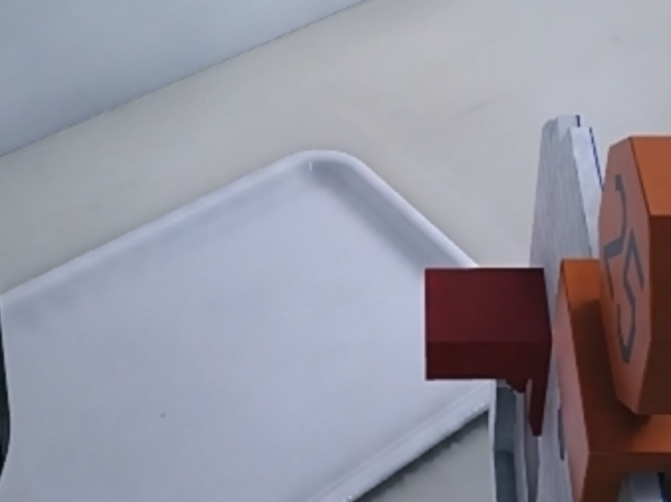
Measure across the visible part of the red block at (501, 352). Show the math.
Physical size ≈ 3.0 cm
Edges: (425, 352), (551, 352)
Apparent size = 551 − 425 = 126 px
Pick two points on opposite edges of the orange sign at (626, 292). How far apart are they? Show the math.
Physical size ≈ 5.0 cm
Edges: (621, 139), (632, 471)
Apparent size = √((632 − 621)² + (471 − 139)²) = 332 px
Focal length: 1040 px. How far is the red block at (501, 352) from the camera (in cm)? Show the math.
Distance from the camera = focal length × physical size / apparent size = 1040 × 3.0 / 126 = 24.8 cm
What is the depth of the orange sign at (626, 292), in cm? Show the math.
Distance from the camera = focal length × physical size / apparent size = 1040 × 5.0 / 332 = 15.7 cm
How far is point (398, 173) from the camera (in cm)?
59.2
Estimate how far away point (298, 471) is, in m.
0.443
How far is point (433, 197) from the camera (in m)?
0.576
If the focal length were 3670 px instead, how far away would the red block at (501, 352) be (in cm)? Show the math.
Distance from the camera = focal length × physical size / apparent size = 3670 × 3.0 / 126 = 87.4 cm
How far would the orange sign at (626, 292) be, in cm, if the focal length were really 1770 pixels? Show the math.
Distance from the camera = focal length × physical size / apparent size = 1770 × 5.0 / 332 = 26.7 cm
